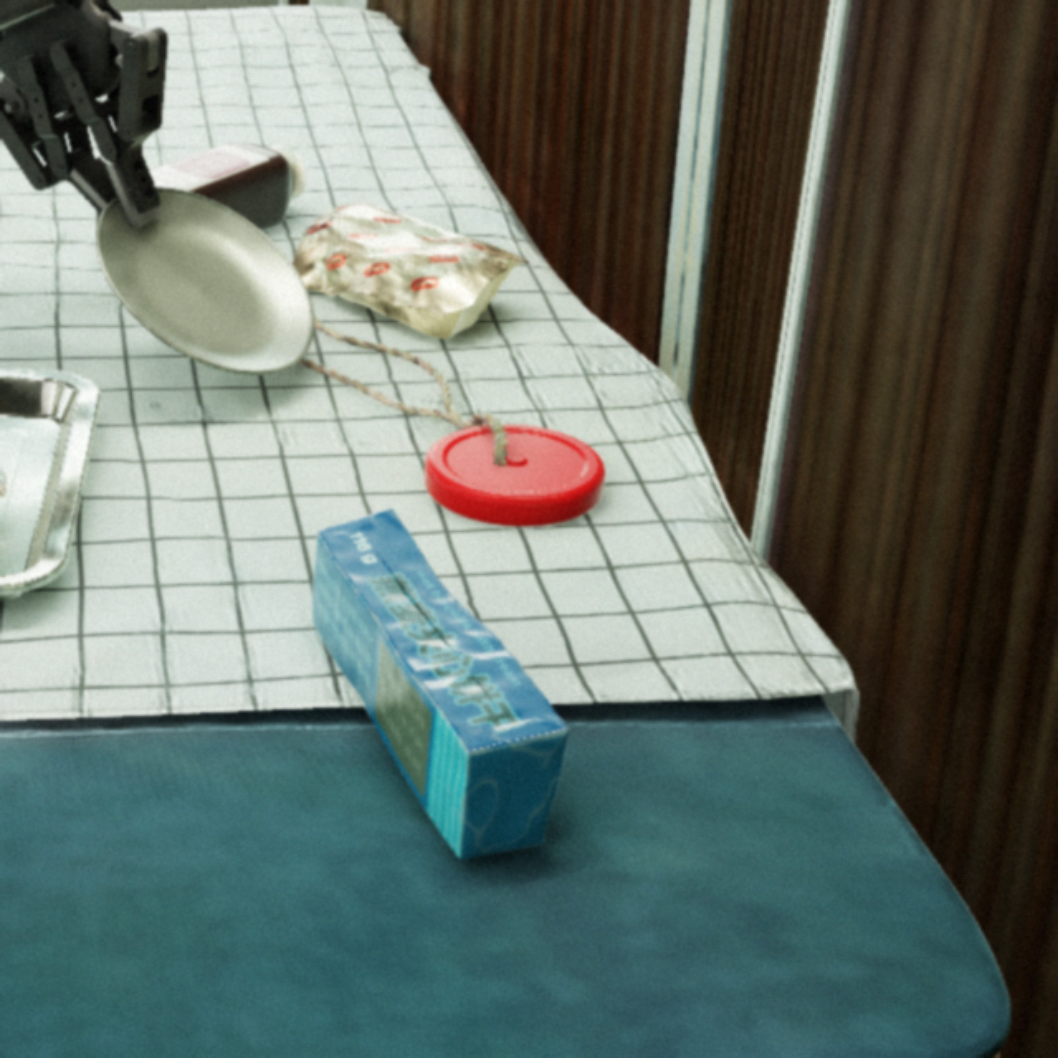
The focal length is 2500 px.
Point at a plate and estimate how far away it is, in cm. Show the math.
Position in the image: (215, 286)
Opposite edges: (105, 206), (303, 355)
Span in pixels = √((303 - 105)² + (355 - 206)²) = 248 px
True span ≈ 13.5 cm
Distance from the camera = focal length × true span / span in pixels = 2500 × 13.5 / 248 = 136.1 cm
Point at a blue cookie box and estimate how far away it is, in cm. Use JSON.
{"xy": [506, 728], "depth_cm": 99.0}
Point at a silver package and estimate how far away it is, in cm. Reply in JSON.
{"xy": [424, 286], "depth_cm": 145.7}
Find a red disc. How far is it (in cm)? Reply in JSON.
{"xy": [524, 493], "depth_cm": 125.6}
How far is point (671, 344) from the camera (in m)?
1.827
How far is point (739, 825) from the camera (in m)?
1.034
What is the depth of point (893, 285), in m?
1.192
